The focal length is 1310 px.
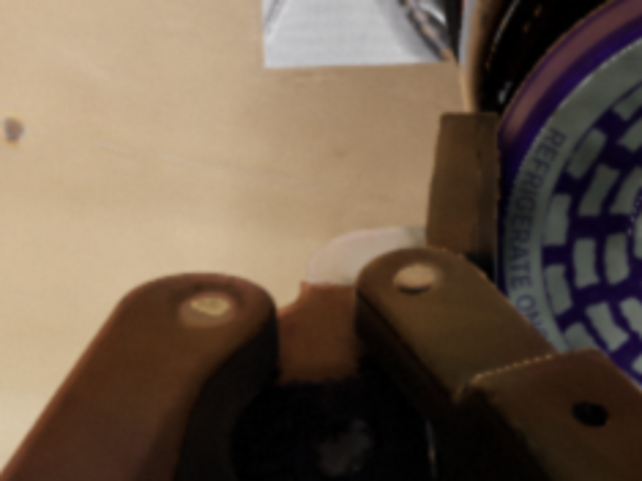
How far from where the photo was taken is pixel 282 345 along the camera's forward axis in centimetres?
12.3

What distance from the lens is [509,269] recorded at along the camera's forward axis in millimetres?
155

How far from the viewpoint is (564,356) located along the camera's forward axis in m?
0.100

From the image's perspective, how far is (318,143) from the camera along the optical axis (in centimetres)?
31.5

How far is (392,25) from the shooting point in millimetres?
298

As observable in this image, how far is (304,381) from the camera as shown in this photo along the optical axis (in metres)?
0.118

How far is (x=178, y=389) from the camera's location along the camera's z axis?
0.345 feet

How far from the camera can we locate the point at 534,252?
0.503 ft

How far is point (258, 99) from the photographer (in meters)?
0.312
